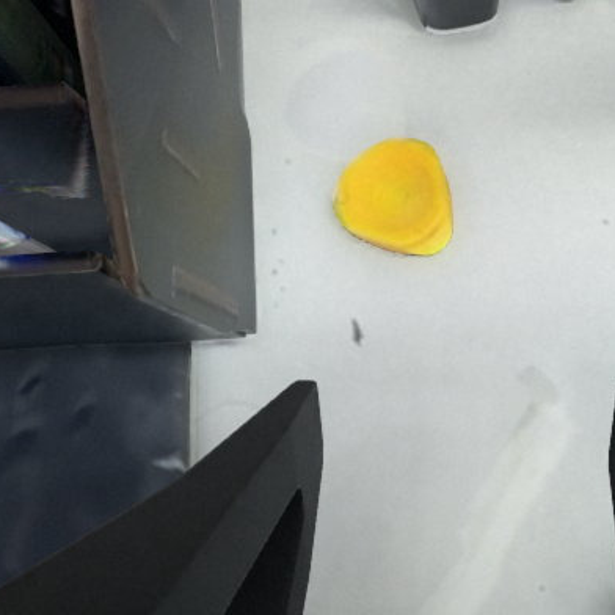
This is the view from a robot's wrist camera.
Prompt: aim check on the yellow pry pick seen at (413, 203), tolerance 3 centimeters
Response: Yes.

Prompt: Compute the distance along the gripper's forward axis from the finger tips to the yellow pry pick seen at (413, 203).
Response: Roughly 9.2 centimeters.

Prompt: Side offset from my fingertips to the point at (123, 311)?
Response: 6.5 centimeters left.

Prompt: Suppose you drive the end effector forward by 2.5 centimeters. Would you still come up short of the point at (14, 429)?
Response: Yes.

Prompt: What lateral offset separates the point at (14, 429) from the gripper's fingertips?
Response: 10.2 centimeters left.

Prompt: Given the gripper's current pointing direction, how far ahead of the fingertips is the point at (123, 311)?
Response: Roughly 3.8 centimeters.

